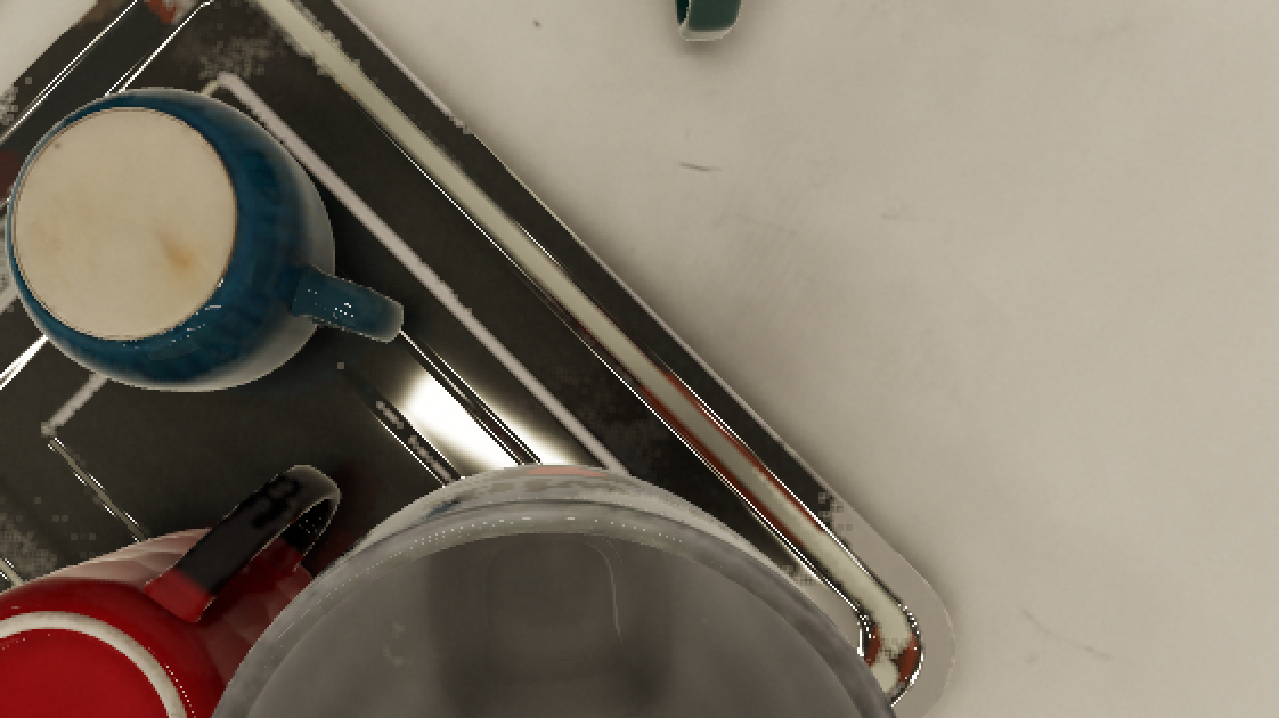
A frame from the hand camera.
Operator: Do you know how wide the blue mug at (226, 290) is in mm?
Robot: 83 mm
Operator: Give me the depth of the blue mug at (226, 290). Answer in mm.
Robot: 234 mm
